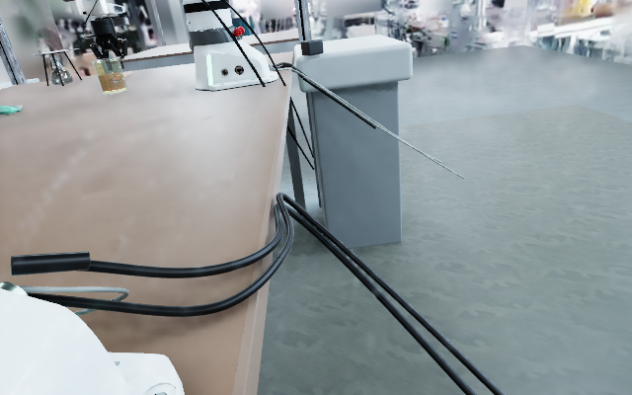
For the spot at pixel (406, 294) versus the spot at pixel (228, 208), the deeper object is the spot at pixel (406, 294).
The depth of the glass beaker at pixel (105, 74) is 114.2 centimetres.
Comparing how far the spot at pixel (304, 343) and the spot at pixel (207, 228) are from the camera, the nearer is the spot at pixel (207, 228).
Relative to the camera, the spot at pixel (231, 85) sits at a depth of 103.7 centimetres.
